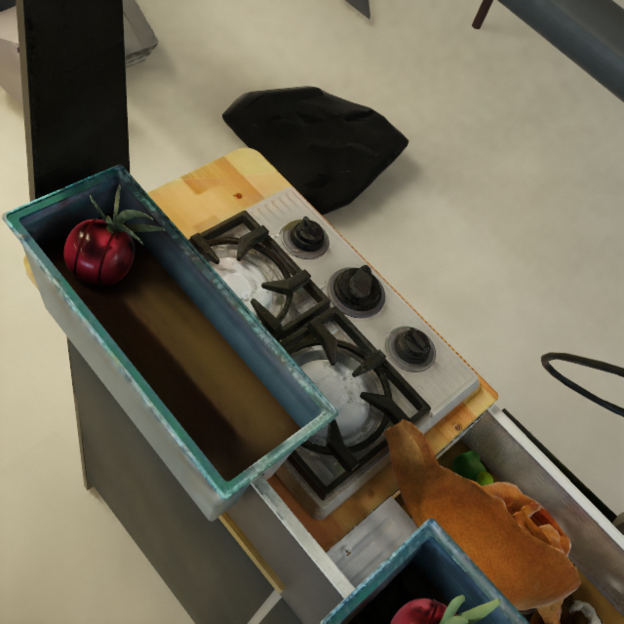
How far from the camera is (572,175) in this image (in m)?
1.82

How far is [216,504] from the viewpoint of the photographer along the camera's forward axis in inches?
20.39

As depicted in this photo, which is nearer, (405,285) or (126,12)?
(405,285)

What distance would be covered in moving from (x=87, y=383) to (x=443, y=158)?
3.824 ft

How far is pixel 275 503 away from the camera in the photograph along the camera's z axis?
53.8 cm

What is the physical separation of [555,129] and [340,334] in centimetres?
139.2

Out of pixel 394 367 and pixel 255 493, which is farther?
pixel 394 367

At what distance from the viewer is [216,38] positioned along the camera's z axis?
71.19 inches

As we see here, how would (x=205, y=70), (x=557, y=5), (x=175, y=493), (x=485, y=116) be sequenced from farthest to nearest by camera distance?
(x=485, y=116) → (x=205, y=70) → (x=175, y=493) → (x=557, y=5)

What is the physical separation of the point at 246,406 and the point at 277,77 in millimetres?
1387

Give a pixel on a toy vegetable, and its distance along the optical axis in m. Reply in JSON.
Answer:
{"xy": [92, 247], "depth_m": 0.546}

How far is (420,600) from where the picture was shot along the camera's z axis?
1.528 feet

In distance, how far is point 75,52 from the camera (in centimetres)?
50.0

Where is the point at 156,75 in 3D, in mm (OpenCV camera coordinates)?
(-352, -535, 1699)

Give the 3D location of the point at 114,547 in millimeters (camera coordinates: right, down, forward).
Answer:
(-301, 359, 1145)

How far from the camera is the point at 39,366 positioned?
1.27 m

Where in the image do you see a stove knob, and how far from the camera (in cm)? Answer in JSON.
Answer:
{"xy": [308, 232], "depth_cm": 76.8}

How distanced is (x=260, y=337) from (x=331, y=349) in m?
0.17

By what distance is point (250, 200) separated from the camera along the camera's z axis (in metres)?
0.82
